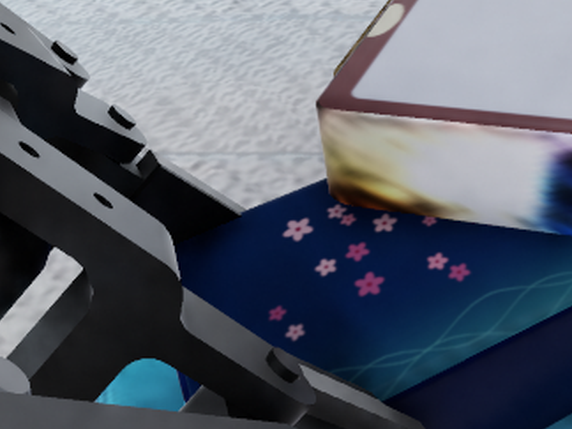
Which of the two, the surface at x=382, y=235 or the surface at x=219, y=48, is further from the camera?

The surface at x=219, y=48.

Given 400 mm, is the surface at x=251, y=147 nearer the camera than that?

Yes.

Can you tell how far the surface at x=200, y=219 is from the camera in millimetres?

About 165 mm.

